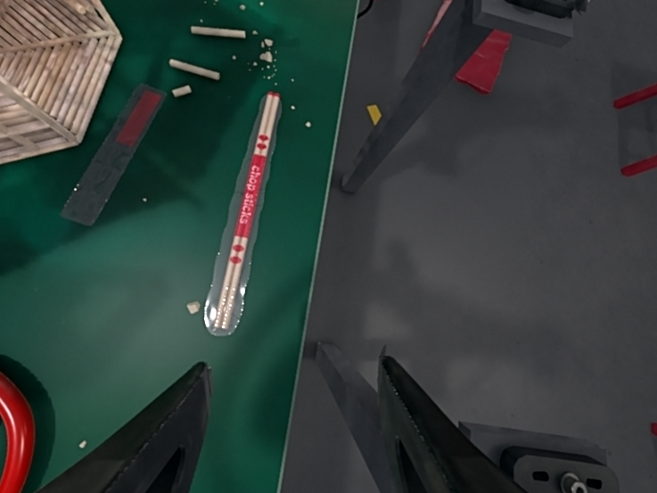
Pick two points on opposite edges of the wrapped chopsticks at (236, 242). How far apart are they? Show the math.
Physical size ≈ 17.6 cm
Endpoints: (218, 336), (266, 95)
Apparent size = √((266 − 218)² + (336 − 95)²) = 246 px
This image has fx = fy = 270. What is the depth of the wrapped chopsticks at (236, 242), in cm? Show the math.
Depth = focal length × physical size / apparent size = 270 × 17.6 / 246 = 19.3 cm
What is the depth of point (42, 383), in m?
0.157
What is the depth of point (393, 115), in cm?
53.8
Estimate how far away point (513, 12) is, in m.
0.255
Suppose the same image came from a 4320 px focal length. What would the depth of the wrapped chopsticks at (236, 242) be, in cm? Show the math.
Depth = focal length × physical size / apparent size = 4320 × 17.6 / 246 = 309.1 cm
